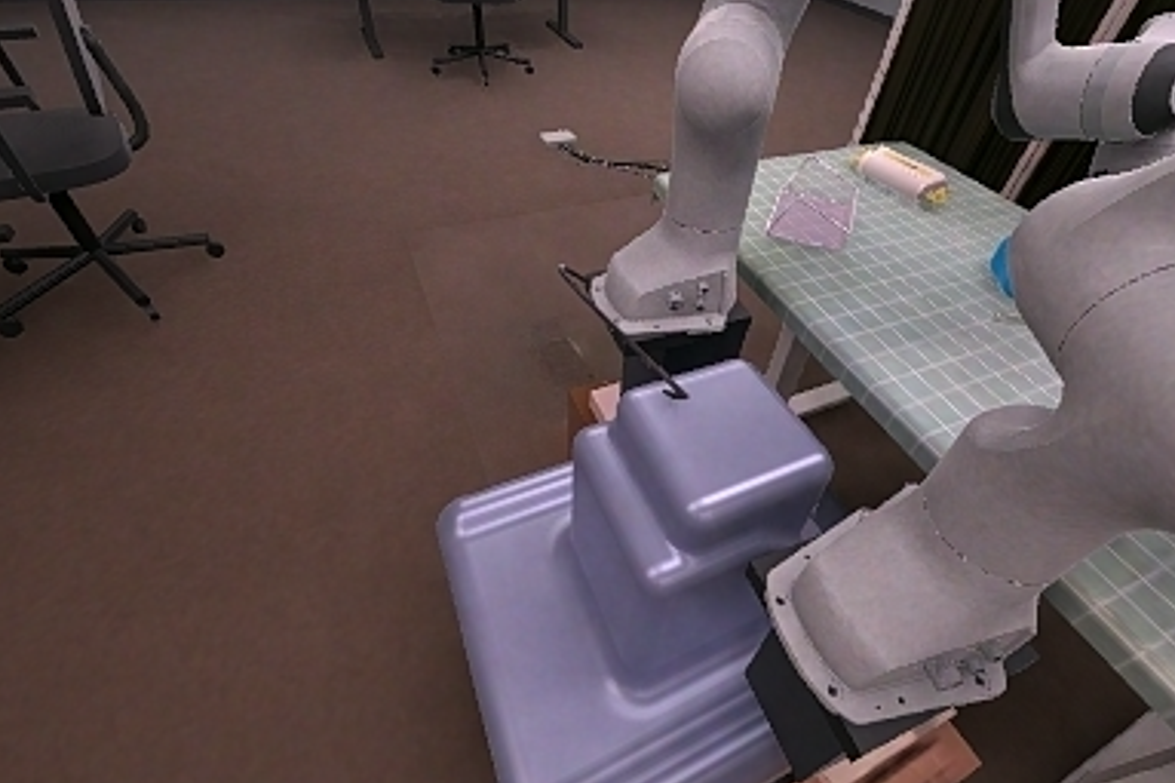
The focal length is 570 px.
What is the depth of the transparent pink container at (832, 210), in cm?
114.0
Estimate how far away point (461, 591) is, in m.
0.899
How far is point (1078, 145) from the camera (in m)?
1.369
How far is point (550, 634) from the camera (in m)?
0.852
